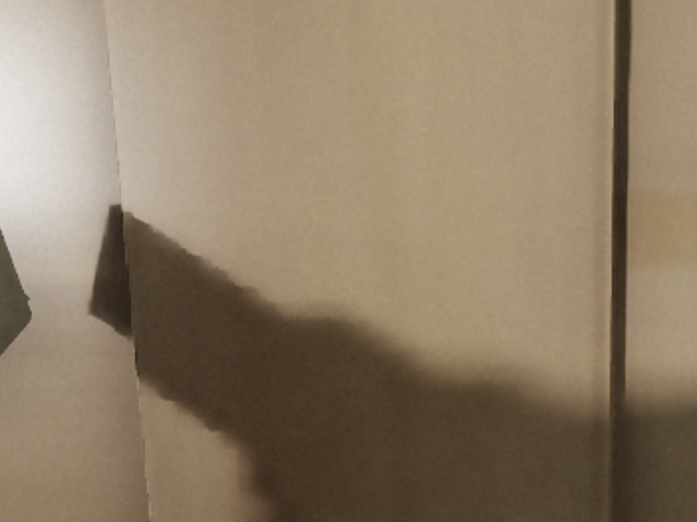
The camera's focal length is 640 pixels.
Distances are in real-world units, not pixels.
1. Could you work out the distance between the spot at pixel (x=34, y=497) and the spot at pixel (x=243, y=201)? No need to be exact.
About 5 cm
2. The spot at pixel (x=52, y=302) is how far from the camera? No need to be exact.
About 9 cm
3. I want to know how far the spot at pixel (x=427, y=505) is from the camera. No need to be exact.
About 8 cm
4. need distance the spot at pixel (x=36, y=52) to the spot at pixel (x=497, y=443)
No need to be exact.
About 8 cm
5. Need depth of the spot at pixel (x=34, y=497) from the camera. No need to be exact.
About 9 cm
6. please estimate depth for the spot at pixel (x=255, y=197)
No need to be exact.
About 8 cm
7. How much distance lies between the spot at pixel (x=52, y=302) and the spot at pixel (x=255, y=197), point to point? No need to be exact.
About 3 cm
